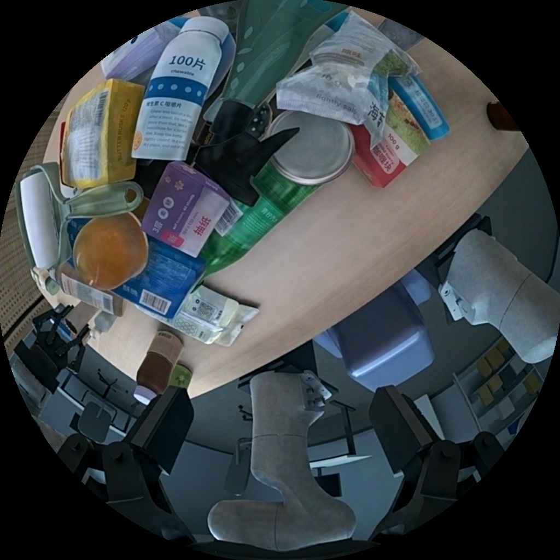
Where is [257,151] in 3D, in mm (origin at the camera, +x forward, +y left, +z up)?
(124, 17, 96)

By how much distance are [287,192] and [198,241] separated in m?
0.090

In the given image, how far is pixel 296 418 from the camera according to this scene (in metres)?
0.309

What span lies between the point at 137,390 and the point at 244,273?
0.269 m

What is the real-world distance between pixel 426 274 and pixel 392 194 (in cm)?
27.4

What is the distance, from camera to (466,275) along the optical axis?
8.58 inches

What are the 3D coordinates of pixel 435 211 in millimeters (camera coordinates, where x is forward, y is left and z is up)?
(218, -235, 103)

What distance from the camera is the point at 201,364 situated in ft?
1.283

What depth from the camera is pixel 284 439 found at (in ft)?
0.871

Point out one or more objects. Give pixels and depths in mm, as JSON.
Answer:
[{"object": "round orange container", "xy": [105, 264], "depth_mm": 112}, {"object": "white pill bottle", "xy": [180, 84], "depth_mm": 70}, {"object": "dark green translucent bottle", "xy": [252, 62], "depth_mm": 78}, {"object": "lint roller", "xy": [114, 196], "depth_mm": 101}]

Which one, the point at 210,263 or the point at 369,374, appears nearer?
the point at 210,263

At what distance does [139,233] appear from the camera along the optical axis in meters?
0.144

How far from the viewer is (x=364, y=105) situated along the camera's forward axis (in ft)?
0.327

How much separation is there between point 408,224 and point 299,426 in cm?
39.5

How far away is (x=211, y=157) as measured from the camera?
12.6 centimetres

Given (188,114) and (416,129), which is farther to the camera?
(416,129)

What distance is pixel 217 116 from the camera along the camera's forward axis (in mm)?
113

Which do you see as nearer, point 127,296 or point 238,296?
point 127,296
